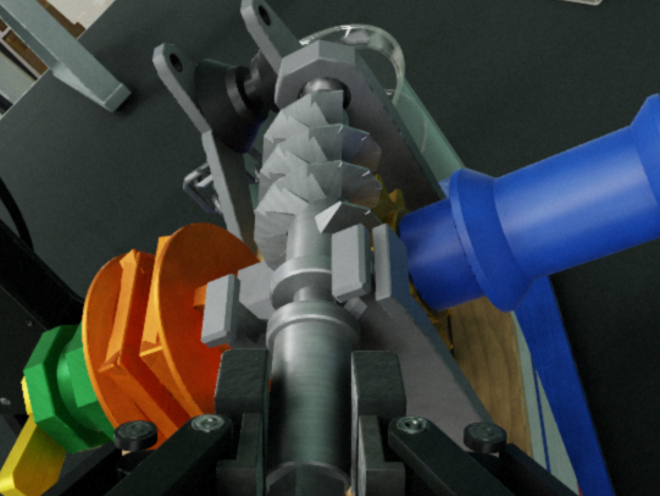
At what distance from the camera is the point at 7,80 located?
1.42 metres

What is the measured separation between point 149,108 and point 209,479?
59.9 centimetres

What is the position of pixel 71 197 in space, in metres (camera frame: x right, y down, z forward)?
(-0.203, -0.040, 0.666)

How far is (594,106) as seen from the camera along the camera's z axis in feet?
1.42

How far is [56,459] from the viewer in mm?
233

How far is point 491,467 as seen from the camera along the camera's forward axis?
0.12 m

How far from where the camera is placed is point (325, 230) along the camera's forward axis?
6.44 inches

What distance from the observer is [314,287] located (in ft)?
0.52

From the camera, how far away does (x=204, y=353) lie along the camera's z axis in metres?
0.21

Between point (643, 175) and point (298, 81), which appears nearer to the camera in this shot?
point (643, 175)

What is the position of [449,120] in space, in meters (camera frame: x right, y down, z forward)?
(0.067, -0.072, 0.483)

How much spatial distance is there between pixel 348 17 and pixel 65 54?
0.766 feet

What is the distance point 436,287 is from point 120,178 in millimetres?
492

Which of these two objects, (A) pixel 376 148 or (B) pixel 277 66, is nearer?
(A) pixel 376 148

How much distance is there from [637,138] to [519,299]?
4.2 centimetres

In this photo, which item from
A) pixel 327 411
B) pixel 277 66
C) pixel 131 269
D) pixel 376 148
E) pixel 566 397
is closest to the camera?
pixel 327 411

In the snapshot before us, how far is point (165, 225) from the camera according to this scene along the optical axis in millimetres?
574
